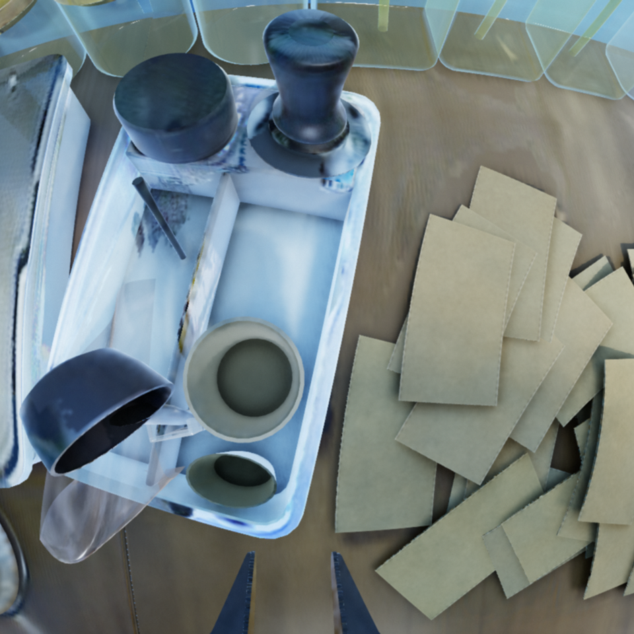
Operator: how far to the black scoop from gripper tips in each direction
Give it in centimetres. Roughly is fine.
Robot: left: 6, up: 4 and forward: 1
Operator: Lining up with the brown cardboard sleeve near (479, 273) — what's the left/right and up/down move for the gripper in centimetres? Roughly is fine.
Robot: right: 12 and up: 2
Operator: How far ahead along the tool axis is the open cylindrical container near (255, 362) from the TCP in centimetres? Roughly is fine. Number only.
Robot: 14
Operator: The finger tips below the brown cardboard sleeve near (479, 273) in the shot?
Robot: Yes
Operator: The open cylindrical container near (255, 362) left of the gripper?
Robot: Yes
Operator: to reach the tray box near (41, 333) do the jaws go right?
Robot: No
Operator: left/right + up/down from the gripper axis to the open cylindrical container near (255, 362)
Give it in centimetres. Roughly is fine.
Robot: left: 2 and down: 2
